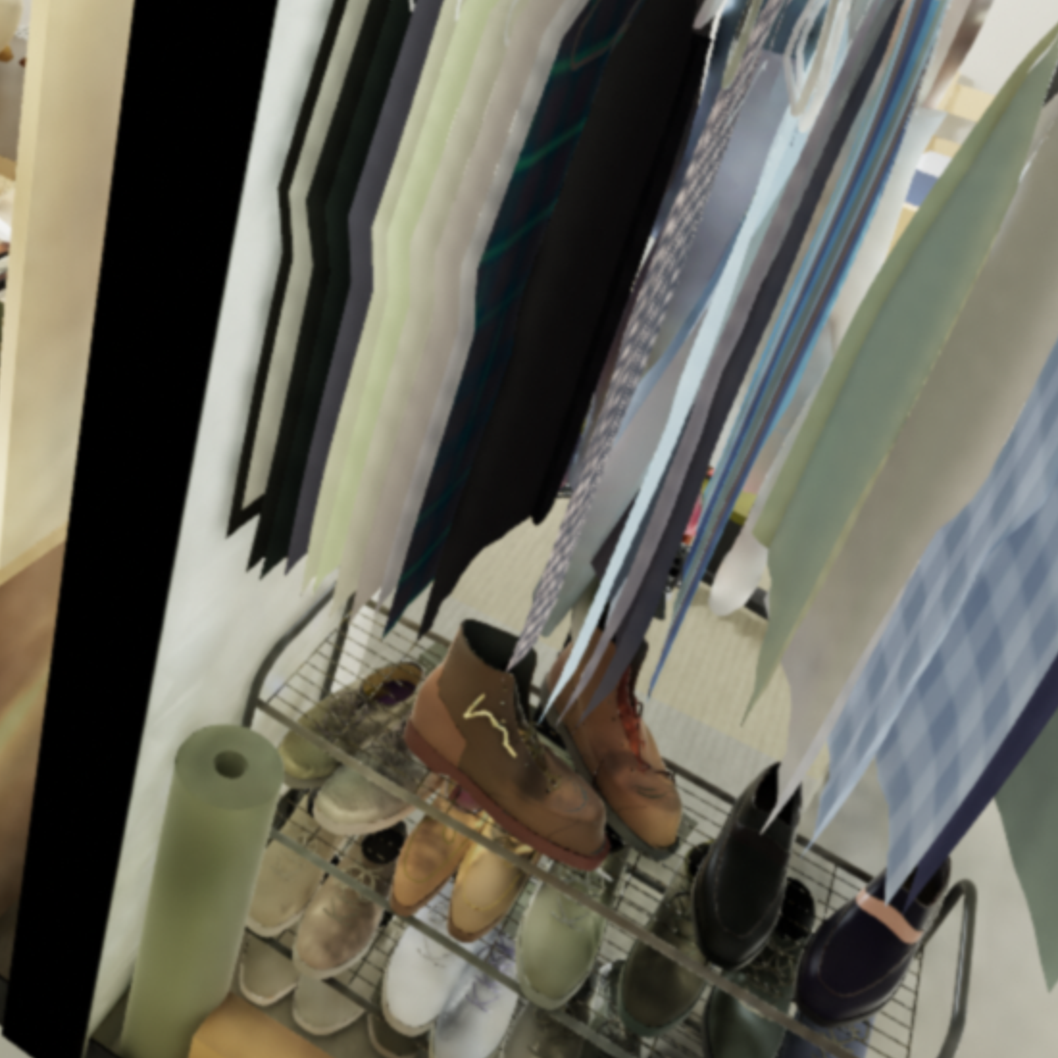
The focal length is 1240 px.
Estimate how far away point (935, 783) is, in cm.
110.7
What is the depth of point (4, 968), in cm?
181.8
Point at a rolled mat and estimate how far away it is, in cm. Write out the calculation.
Pixel: (231, 830)
Edge pixels: (148, 895), (245, 921)
Apparent size = sqrt((245 - 148)^2 + (921 - 895)^2) = 100 px
Physical size ≈ 12.2 cm
Distance from the camera = focal length * physical size / apparent size = 1240 * 12.2 / 100 = 151.3 cm
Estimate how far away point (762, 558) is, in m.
1.506
